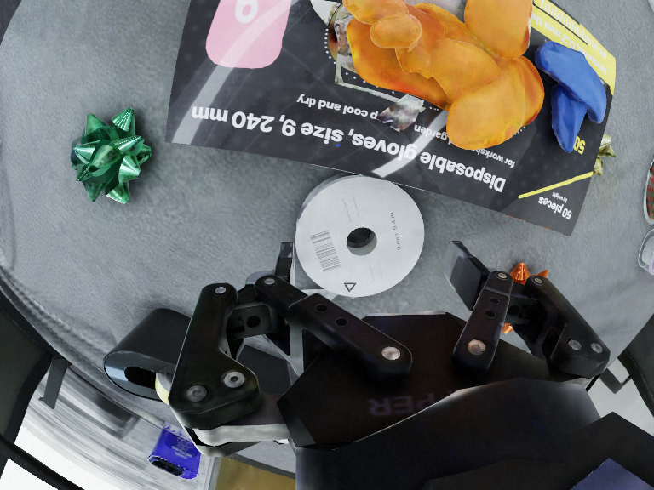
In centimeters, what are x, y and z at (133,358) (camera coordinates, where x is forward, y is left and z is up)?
(16.9, 13.8, -8.1)

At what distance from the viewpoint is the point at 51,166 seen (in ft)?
0.543

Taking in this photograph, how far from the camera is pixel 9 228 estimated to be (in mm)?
182

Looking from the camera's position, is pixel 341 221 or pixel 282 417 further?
pixel 341 221

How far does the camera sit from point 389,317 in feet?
0.321

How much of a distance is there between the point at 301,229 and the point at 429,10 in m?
0.138

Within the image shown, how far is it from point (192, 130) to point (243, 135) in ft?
0.080

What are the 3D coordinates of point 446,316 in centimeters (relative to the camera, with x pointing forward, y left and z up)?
(9.7, -4.2, -2.5)

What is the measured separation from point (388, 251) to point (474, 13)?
145mm

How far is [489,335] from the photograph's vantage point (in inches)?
3.03

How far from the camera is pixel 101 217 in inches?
7.37

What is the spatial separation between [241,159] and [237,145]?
60 mm

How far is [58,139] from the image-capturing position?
15.7 cm

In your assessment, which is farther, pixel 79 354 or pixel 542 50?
pixel 79 354

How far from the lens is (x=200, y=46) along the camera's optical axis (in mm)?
101

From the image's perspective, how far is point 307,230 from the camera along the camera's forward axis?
0.590 ft

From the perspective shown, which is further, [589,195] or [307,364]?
[589,195]

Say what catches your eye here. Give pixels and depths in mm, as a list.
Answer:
- green bow [112,151]: 145 mm
- white ribbon spool [331,207]: 175 mm
